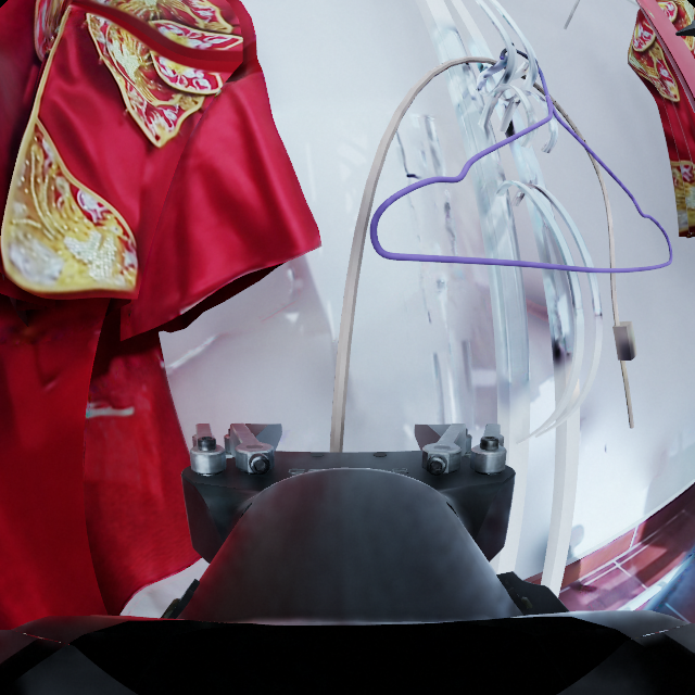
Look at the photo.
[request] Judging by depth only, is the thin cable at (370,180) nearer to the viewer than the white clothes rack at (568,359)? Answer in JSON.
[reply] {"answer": true}
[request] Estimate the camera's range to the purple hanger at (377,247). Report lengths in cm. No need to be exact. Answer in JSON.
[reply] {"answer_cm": 19}
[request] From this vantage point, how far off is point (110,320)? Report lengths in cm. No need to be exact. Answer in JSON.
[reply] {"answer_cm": 41}
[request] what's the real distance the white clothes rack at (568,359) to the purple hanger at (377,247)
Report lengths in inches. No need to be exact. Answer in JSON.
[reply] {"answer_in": 9}
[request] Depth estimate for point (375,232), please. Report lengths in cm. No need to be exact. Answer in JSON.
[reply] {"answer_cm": 19}
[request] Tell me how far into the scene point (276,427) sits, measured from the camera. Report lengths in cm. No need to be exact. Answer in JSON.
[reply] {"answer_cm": 18}
